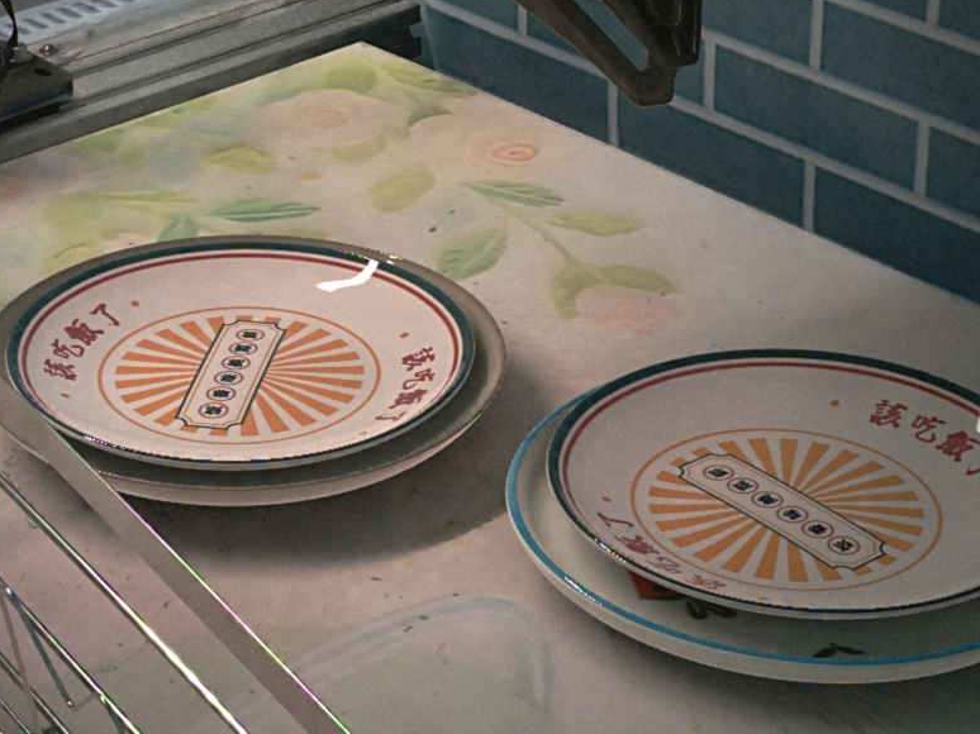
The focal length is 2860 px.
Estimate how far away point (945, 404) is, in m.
1.07
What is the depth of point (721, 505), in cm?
102.4
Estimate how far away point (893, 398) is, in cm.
107.9
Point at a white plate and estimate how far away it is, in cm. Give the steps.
Pixel: (212, 400)
Edges: (5, 356), (473, 356)
Size in the image = 473 - 5 = 468 px
Physical size ~ 18.1 cm
Distance = focal length * physical size / size in the image = 2860 * 18.1 / 468 = 110.6 cm
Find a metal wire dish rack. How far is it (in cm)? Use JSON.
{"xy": [77, 476], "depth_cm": 87.0}
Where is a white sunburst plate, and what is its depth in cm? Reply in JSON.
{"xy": [866, 519], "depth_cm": 101.5}
